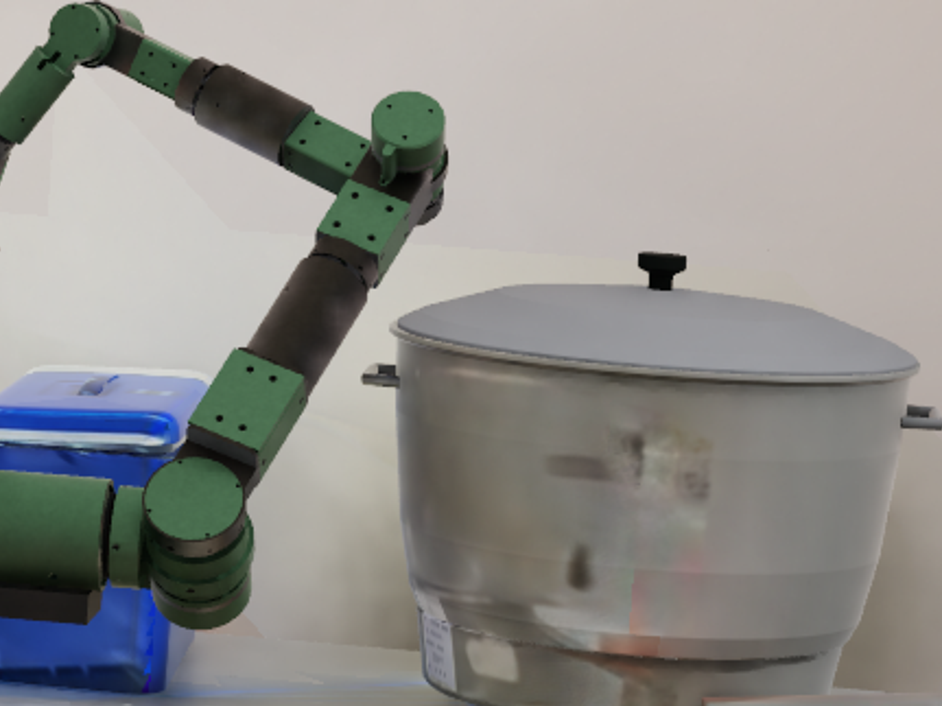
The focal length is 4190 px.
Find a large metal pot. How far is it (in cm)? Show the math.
Location: (521, 527)
Edge pixels: (400, 522), (878, 562)
Size in pixels = sqrt((878 - 400)^2 + (562 - 522)^2) = 480 px
Physical size ≈ 46.7 cm
Depth = focal length * physical size / size in pixels = 4190 * 46.7 / 480 = 407.7 cm
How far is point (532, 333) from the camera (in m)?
3.988
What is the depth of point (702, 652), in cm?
399.0
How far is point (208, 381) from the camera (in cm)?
447.0
